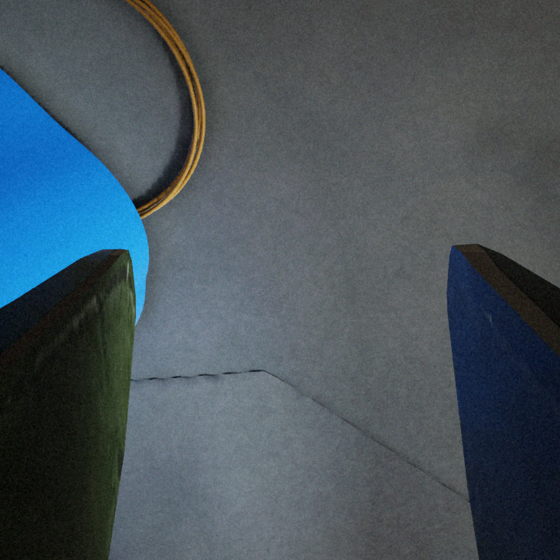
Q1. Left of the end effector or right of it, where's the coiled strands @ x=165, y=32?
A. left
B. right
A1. A

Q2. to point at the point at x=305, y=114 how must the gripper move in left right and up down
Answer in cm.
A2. 0.5 cm to the right / 1.5 cm up

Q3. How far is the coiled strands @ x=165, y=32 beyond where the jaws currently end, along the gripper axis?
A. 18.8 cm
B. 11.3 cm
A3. A

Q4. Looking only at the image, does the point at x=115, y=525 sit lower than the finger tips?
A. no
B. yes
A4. B

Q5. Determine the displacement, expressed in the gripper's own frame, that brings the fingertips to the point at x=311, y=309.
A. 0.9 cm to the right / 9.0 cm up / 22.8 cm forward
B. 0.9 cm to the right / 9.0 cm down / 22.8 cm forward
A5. B

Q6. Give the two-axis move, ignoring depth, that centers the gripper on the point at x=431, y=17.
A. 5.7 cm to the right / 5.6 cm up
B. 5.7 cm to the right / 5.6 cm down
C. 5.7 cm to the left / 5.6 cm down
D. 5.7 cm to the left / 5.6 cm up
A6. A

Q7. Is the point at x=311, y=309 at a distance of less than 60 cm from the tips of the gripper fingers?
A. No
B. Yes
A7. B

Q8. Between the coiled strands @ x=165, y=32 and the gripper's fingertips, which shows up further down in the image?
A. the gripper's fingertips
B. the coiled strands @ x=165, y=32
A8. A

